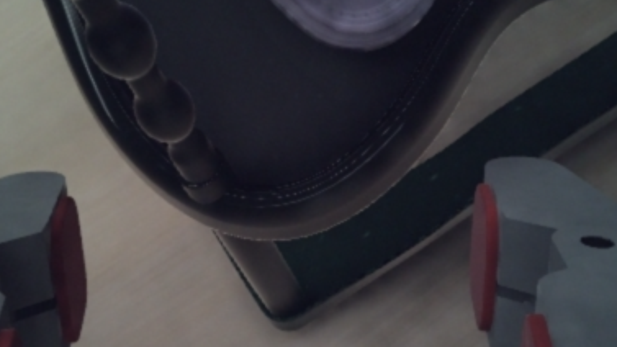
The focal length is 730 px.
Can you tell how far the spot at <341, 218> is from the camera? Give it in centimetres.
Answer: approx. 23.6 centimetres
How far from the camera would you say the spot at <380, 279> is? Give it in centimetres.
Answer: approx. 32.2 centimetres
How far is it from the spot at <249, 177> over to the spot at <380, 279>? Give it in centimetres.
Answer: approx. 10.5 centimetres
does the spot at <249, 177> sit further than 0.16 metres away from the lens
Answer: yep
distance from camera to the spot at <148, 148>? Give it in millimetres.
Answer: approx. 235 millimetres
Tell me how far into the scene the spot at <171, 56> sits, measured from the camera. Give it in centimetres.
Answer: approx. 25.0 centimetres
